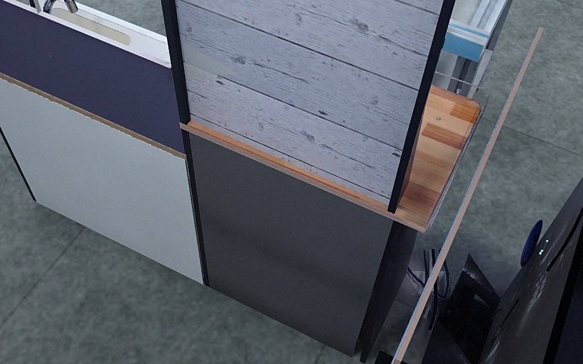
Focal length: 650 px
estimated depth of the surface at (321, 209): 0.96 metres.
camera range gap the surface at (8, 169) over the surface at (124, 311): 0.20 metres.
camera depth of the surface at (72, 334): 1.32 metres.
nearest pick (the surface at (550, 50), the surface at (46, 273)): The surface at (46, 273).
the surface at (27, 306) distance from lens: 1.35 metres.
